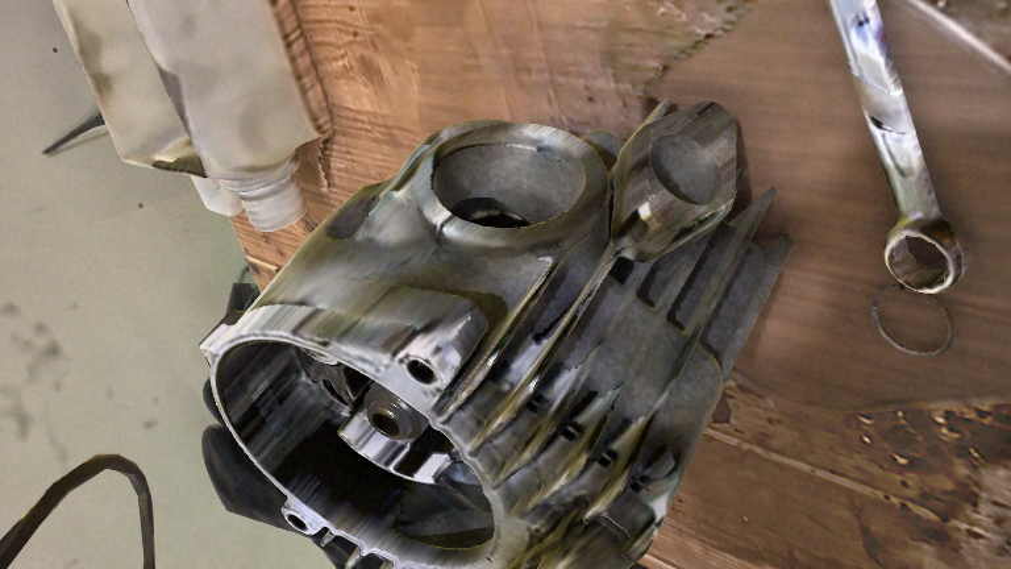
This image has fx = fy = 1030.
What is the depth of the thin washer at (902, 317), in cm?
27.5
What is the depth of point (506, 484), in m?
0.25
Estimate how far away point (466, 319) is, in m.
0.23
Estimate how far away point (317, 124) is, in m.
0.45
